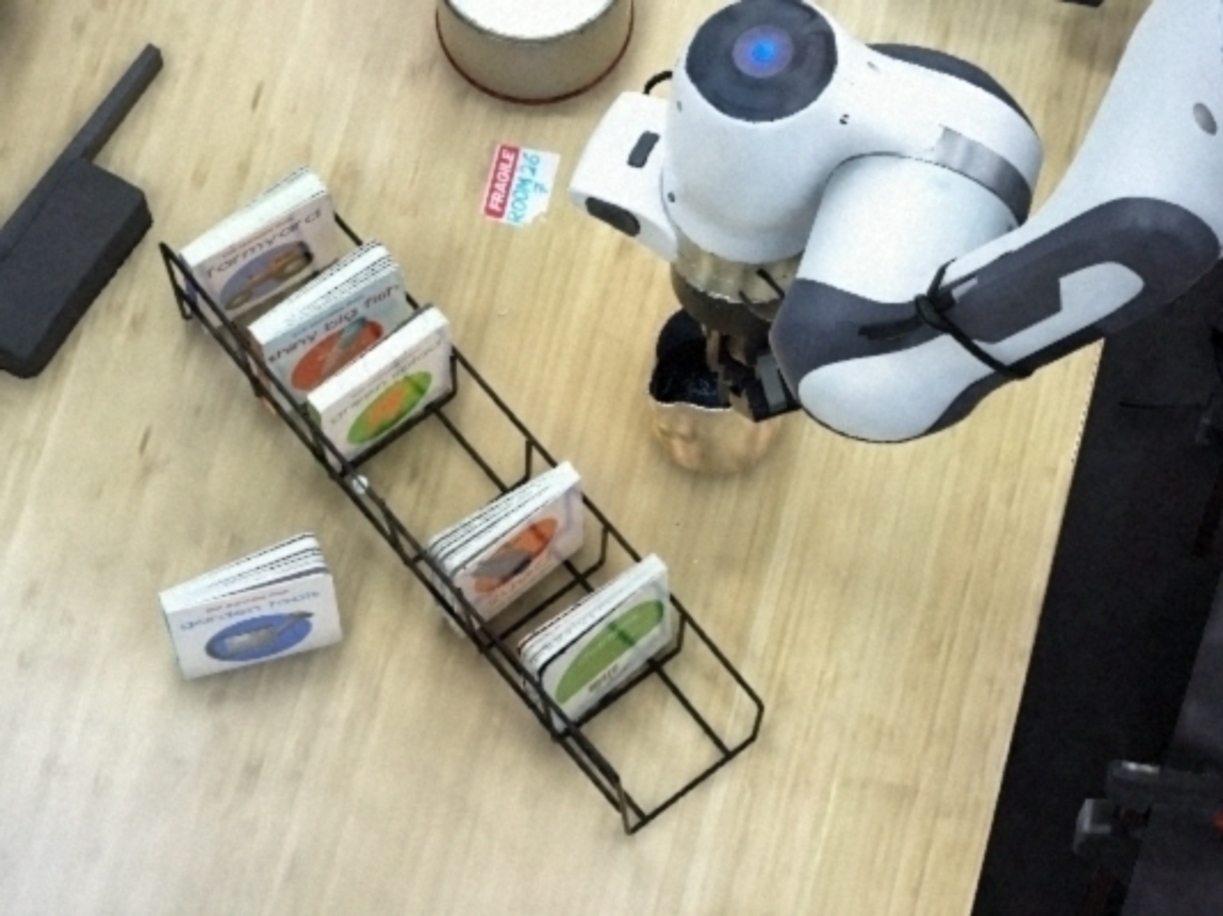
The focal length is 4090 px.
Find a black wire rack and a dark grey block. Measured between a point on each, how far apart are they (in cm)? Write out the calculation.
Black wire rack: at (317, 432), depth ~ 219.5 cm
Dark grey block: at (49, 251), depth ~ 232.1 cm
Difference in the image plane ~ 19.5 cm
Depth difference = 232.1 - 219.5 = 12.6 cm
Total distance = sqrt(difference in the image plane**2 + depth difference**2) = sqrt(19.5**2 + 12.6**2) = 23.2 cm
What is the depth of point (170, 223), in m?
2.362
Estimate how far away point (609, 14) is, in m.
2.332
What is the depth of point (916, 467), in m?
2.313
